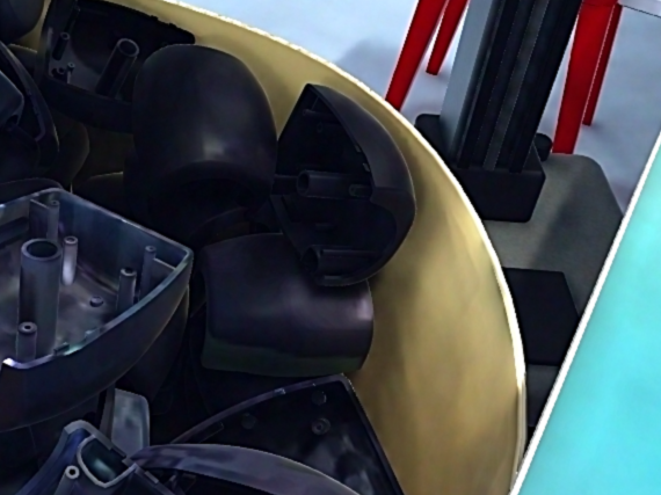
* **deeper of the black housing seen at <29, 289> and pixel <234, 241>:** pixel <234, 241>
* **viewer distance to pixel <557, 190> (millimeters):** 1236
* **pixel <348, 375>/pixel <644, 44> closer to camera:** pixel <348, 375>
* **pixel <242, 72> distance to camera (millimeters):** 628
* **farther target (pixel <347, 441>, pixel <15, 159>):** pixel <15, 159>
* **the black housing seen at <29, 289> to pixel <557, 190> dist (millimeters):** 979
